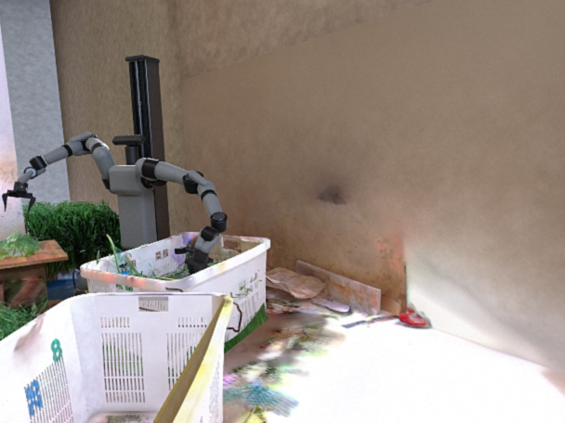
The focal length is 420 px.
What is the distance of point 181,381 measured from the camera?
0.754m

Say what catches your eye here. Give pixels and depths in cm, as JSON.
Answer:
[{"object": "crumpled red bag", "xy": [417, 321], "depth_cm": 178.8}, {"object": "white crate", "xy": [69, 323], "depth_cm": 115.5}, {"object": "slab", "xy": [372, 299], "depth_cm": 192.9}]

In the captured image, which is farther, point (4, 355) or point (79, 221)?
point (79, 221)

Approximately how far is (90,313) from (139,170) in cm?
79.2

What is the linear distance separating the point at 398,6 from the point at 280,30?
76.0cm

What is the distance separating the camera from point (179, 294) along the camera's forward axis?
3.951 feet

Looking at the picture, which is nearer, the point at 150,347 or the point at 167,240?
the point at 150,347

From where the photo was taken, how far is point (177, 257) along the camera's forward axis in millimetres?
1982

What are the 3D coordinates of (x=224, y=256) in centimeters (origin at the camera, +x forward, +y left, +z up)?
(199.7, 27.6, -21.4)

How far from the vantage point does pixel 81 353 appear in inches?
47.09

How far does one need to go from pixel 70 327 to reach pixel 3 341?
243 millimetres

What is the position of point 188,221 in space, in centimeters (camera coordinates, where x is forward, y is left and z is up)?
(341.9, 76.8, -8.0)

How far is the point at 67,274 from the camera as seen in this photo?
2.514m

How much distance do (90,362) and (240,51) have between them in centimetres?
200.5

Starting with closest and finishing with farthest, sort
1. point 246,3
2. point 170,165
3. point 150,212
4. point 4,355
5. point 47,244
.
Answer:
1. point 4,355
2. point 170,165
3. point 150,212
4. point 47,244
5. point 246,3

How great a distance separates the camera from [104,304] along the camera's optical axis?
3.977ft

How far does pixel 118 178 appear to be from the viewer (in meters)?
1.987

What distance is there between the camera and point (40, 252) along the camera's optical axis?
6.704 ft
